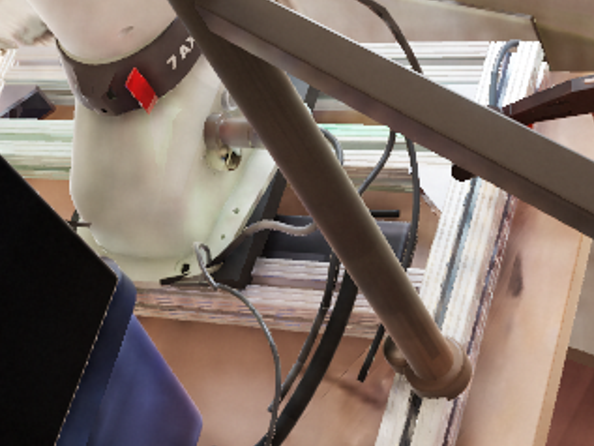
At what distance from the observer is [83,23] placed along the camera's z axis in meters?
0.889

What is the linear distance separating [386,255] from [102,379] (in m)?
0.176

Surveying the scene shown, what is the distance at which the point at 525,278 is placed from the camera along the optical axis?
915 mm

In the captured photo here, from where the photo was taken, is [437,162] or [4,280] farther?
[437,162]

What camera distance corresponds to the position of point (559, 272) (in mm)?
907

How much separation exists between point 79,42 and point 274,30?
1.329 feet

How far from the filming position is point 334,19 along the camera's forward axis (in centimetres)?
127.1

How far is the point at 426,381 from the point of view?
0.840 m

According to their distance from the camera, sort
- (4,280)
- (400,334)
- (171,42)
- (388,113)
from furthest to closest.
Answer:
(171,42), (400,334), (4,280), (388,113)

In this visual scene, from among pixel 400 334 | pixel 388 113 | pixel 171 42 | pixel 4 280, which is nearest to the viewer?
pixel 388 113

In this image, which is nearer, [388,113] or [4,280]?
[388,113]

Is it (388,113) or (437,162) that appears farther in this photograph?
(437,162)

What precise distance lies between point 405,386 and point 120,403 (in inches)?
7.55

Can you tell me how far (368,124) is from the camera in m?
1.047

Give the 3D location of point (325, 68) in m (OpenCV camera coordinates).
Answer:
(0.011, -0.059, 0.511)

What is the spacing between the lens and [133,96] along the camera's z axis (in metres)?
0.925

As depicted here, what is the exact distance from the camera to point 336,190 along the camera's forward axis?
679mm

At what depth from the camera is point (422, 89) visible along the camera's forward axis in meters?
0.487

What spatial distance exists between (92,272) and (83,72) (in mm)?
240

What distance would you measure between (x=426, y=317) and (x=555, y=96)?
20.5cm

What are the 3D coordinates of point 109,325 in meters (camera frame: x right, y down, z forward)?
(-0.107, 0.058, 0.751)

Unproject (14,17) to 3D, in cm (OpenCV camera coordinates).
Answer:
(-35.1, -25.4, 163.7)

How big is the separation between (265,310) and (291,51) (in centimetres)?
44.4
